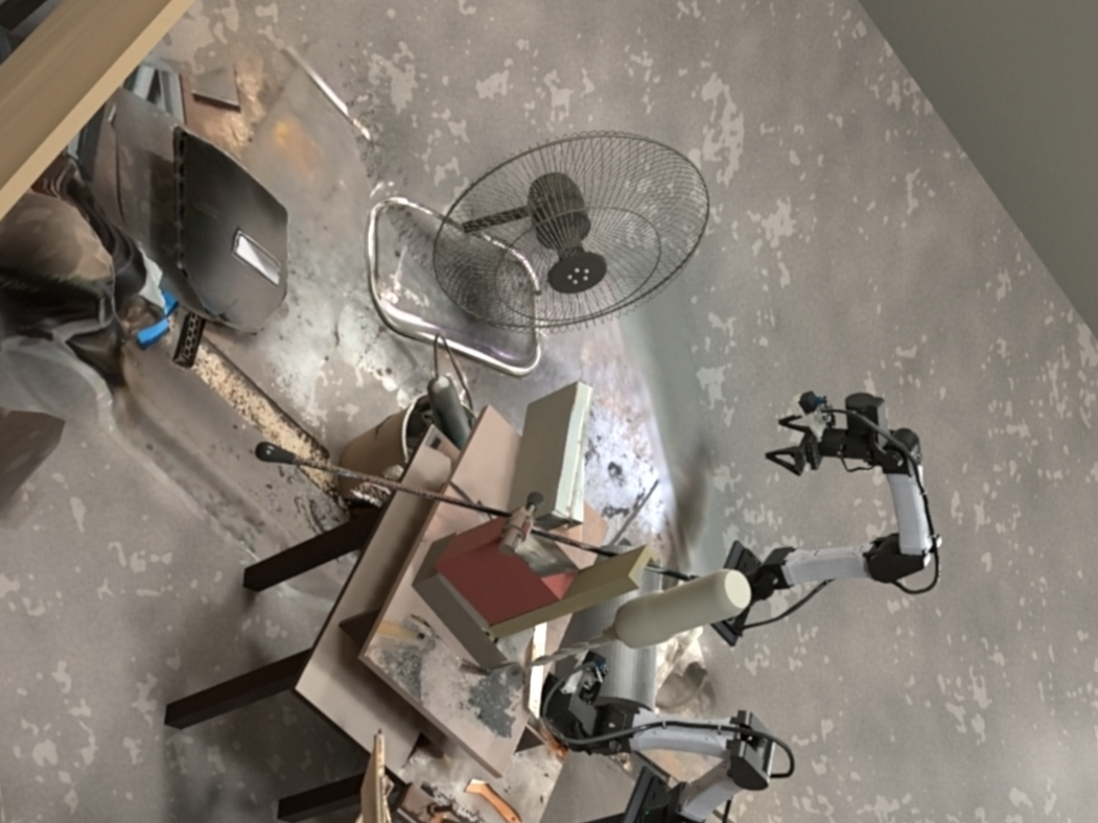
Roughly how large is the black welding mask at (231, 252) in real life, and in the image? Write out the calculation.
True size ≈ 35.1 cm
Endpoints: (230, 155), (233, 326)
Apparent size = sqrt((233 - 230)^2 + (326 - 155)^2) = 171 px
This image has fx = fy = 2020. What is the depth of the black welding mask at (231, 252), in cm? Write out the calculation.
Distance = focal length * true size / apparent size = 2020 * 35.1 / 171 = 414.6 cm
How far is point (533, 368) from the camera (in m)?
4.74
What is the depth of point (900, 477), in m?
3.82
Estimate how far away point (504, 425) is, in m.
3.59
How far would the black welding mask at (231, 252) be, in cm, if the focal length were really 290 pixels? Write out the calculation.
Distance = focal length * true size / apparent size = 290 * 35.1 / 171 = 59.5 cm
